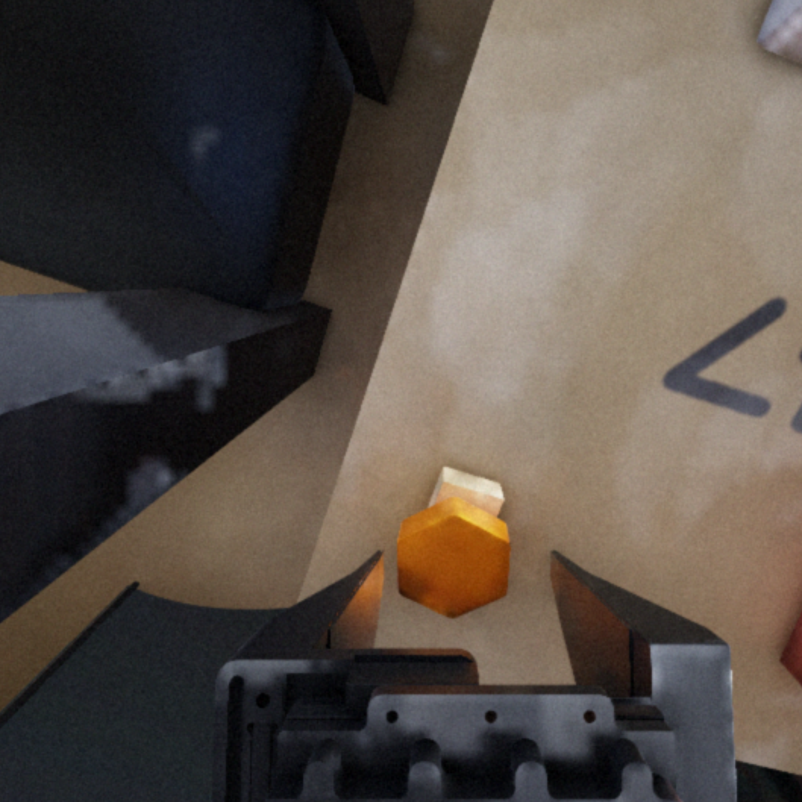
In your own frame, how far and which ways do you need to move to touch point [8, 460]? Answer: Roughly 233 mm left, 44 mm up and 23 mm forward.
